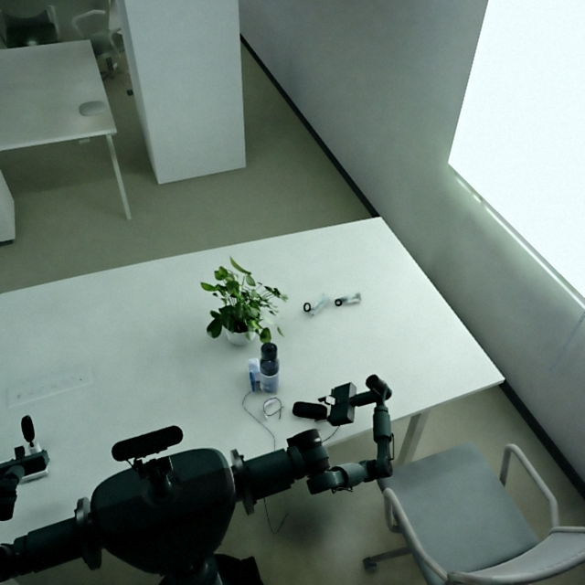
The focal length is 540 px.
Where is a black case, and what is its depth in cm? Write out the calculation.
Pixel: (308, 409)
Endpoints: (292, 408), (327, 413)
Apparent span = sqrt((327 - 292)^2 + (413 - 408)^2) = 35 px
Real span ≈ 13.1 cm
Distance = focal length * real span / apparent span = 540 * 13.1 / 35 = 202.1 cm
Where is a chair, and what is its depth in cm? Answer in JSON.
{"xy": [487, 547], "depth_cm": 201.5}
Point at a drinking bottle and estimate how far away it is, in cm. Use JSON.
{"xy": [271, 372], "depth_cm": 201.5}
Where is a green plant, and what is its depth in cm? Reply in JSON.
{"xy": [238, 325], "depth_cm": 211.9}
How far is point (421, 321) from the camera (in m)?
2.39
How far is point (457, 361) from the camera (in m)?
2.24
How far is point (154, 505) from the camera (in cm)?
126.3
